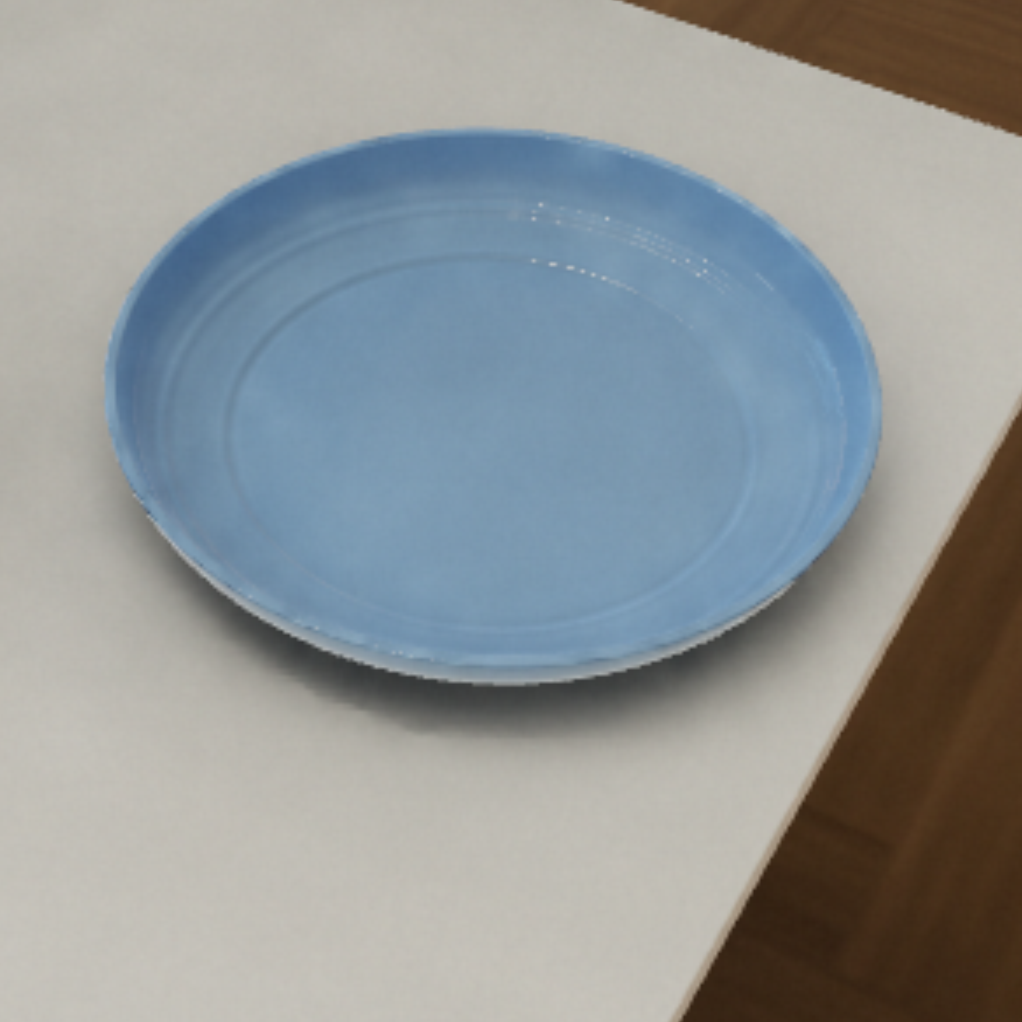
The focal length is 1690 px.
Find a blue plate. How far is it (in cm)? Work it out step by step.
Position in the image: (600, 470)
Edges: (105, 404), (881, 404)
Size in the image = 881 - 105 = 776 px
Real size ≈ 19.6 cm
Depth = focal length · real size / size in the image = 1690 · 19.6 / 776 = 42.7 cm
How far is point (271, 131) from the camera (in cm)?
52.4
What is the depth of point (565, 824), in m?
0.376
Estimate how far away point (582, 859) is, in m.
0.371
